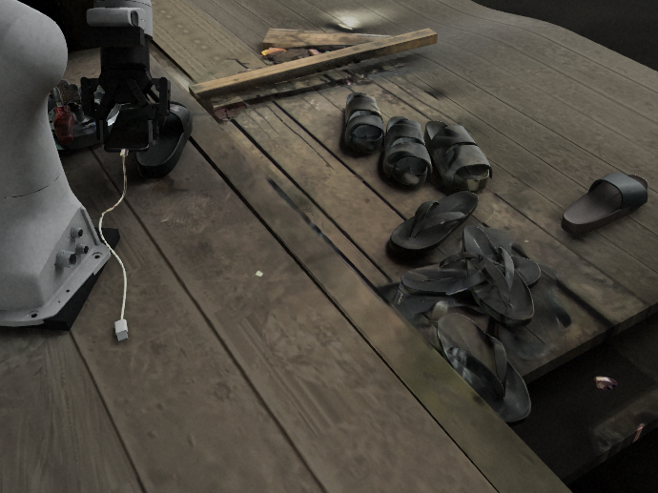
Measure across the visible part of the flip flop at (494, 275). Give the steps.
True size ≈ 9.1 cm
Edge pixels: (471, 290), (513, 265)
Apparent size = sqrt((513 - 471)^2 + (290 - 265)^2) = 49 px
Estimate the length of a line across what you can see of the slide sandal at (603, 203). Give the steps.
True size ≈ 9.3 cm
Edge pixels: (594, 182), (612, 222)
Apparent size = sqrt((612 - 594)^2 + (222 - 182)^2) = 44 px
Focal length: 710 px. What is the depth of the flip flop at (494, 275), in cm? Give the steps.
Distance from the camera = focal length * true size / apparent size = 710 * 9.1 / 49 = 131.9 cm
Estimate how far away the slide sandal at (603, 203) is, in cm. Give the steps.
Distance from the camera = focal length * true size / apparent size = 710 * 9.3 / 44 = 150.1 cm
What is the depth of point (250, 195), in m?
1.205
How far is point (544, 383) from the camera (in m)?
1.277
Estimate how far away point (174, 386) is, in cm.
89.5
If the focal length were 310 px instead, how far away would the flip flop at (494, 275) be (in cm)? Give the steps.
Distance from the camera = focal length * true size / apparent size = 310 * 9.1 / 49 = 57.6 cm
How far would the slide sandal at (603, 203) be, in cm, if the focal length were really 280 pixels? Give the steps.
Distance from the camera = focal length * true size / apparent size = 280 * 9.3 / 44 = 59.2 cm
